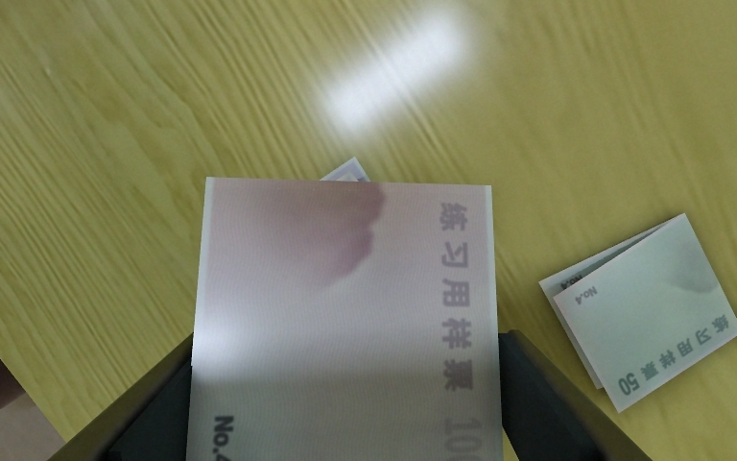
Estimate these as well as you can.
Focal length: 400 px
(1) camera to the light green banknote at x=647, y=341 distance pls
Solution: 189 millimeters
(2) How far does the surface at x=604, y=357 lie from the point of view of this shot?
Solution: 188 millimeters
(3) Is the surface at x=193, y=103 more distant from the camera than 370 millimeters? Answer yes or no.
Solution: no
